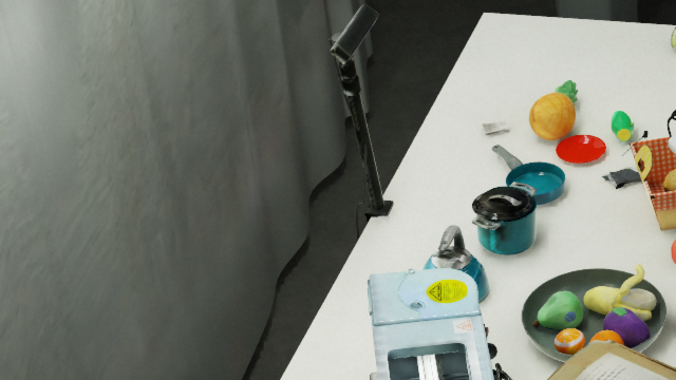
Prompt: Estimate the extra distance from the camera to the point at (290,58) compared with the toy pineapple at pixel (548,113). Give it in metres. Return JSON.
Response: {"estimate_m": 1.06}

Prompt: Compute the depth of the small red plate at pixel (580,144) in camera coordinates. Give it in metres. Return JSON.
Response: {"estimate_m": 4.20}

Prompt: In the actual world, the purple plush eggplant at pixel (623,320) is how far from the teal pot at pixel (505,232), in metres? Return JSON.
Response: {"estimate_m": 0.35}

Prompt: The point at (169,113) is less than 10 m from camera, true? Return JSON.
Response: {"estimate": true}

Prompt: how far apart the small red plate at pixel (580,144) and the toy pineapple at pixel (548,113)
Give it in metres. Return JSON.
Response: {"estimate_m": 0.09}

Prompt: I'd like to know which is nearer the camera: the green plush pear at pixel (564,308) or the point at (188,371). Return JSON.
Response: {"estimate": "green plush pear at pixel (564,308)"}

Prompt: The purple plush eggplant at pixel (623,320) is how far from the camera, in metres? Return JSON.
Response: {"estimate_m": 3.63}

